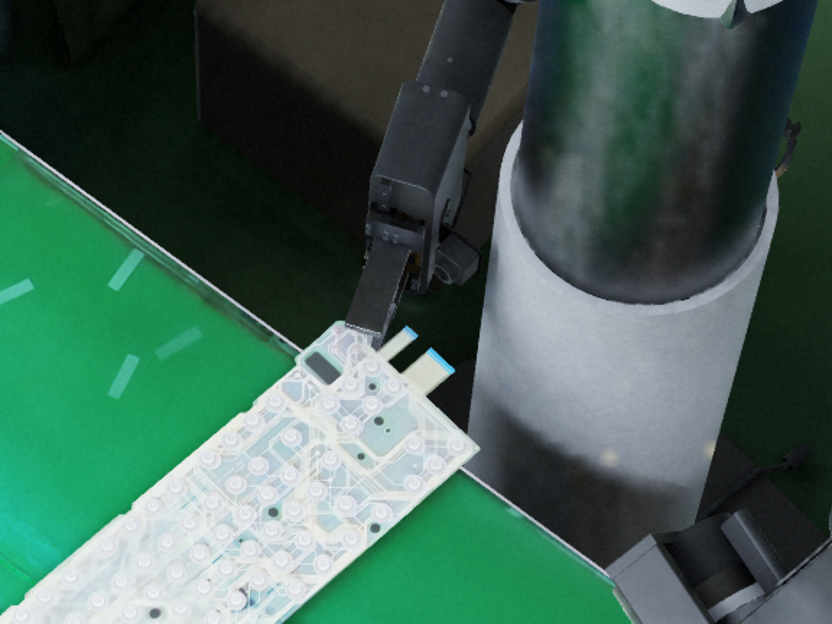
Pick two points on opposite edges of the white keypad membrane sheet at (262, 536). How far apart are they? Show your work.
Real span: about 12.1 cm
Endpoints: (190, 454), (313, 595)
Apparent span = sqrt((313 - 190)^2 + (595 - 454)^2) = 187 px
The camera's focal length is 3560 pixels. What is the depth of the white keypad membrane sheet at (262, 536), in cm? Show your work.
Distance from the camera = focal length * real span / apparent span = 3560 * 12.1 / 187 = 230.4 cm
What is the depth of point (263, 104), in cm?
308.8
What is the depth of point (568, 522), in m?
2.513
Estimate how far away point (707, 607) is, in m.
1.798
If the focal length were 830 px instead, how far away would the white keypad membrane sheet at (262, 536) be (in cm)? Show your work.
Distance from the camera = focal length * real span / apparent span = 830 * 12.1 / 187 = 53.7 cm
